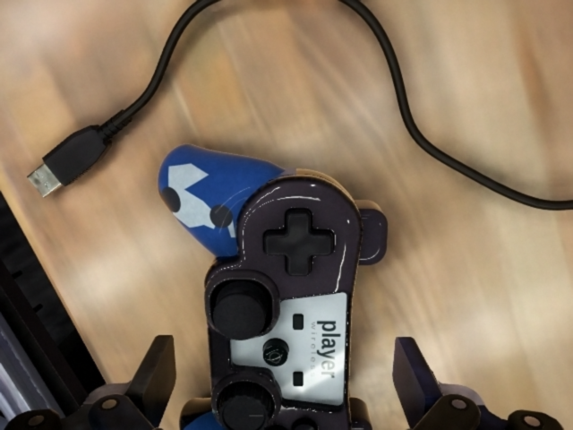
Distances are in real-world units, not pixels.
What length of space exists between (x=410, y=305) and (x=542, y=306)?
58 mm

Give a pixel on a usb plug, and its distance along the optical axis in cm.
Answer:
(60, 172), 20.5 cm

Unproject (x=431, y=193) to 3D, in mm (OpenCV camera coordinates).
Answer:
(63, -9, 198)

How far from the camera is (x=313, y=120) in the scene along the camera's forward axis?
0.20 metres

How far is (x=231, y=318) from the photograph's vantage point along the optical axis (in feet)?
0.52

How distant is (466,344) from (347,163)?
10.4 cm

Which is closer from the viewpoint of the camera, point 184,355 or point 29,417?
point 29,417

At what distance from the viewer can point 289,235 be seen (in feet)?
0.53

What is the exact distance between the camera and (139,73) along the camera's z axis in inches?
7.75

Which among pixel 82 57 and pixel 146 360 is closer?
pixel 146 360

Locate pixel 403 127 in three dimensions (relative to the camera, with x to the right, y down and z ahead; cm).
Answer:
(4.9, -3.6, 19.1)

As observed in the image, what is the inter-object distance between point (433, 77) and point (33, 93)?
0.17m

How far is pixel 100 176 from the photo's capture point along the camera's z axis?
21.3 cm

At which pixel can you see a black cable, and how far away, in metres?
(567, 204), 0.181 metres

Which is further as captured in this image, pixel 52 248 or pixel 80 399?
pixel 80 399

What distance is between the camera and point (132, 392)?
14.1 centimetres

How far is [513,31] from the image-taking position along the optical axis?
0.18 metres

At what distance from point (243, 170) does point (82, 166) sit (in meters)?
0.08

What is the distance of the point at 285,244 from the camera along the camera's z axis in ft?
0.53
